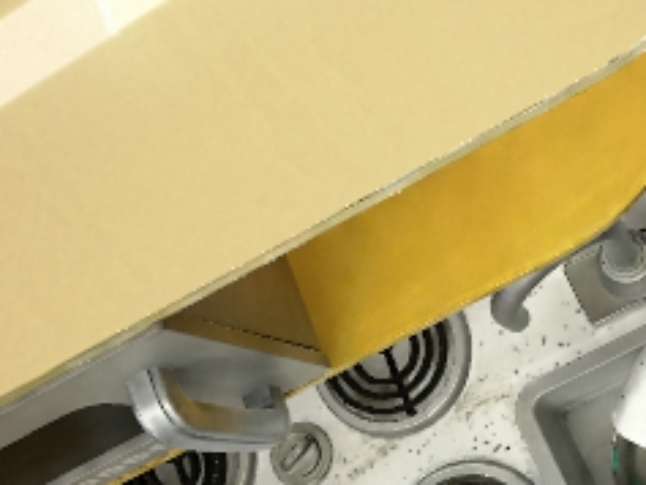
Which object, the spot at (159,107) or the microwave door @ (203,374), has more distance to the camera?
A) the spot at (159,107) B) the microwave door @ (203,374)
B)

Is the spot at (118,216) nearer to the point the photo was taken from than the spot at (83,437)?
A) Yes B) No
A)

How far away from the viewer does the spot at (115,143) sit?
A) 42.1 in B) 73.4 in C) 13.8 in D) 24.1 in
C)

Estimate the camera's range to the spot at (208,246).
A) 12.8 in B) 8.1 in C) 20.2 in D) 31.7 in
A)

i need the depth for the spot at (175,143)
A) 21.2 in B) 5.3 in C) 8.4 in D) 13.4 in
D)

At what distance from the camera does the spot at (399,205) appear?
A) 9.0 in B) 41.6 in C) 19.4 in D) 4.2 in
C)

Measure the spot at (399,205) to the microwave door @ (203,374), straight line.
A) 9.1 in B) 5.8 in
B)

